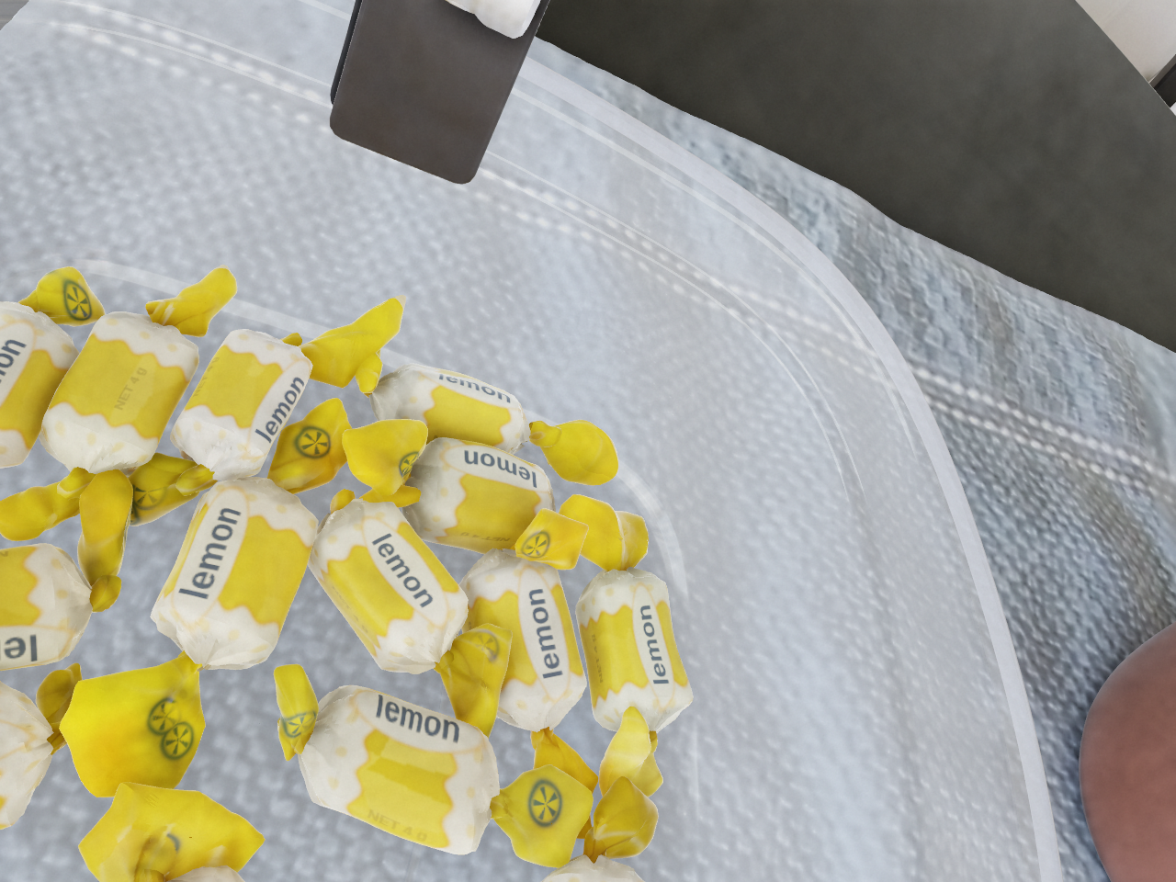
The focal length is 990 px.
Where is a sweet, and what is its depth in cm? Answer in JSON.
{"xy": [627, 600], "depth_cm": 15.8}
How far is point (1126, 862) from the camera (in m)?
0.206
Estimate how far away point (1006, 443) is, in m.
0.279
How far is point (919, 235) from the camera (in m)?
0.308
